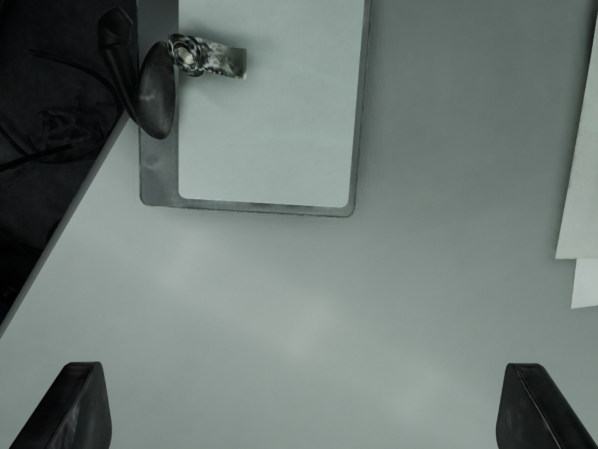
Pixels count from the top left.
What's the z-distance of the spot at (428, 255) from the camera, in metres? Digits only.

0.194

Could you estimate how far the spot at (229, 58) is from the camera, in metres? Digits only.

0.151

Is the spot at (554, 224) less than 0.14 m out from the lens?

No

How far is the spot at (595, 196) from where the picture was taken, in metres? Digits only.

0.182

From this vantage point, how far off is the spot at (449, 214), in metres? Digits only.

0.188

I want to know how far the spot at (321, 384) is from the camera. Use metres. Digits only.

0.215

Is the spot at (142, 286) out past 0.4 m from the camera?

No

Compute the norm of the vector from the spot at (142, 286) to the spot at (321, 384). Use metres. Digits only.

0.079

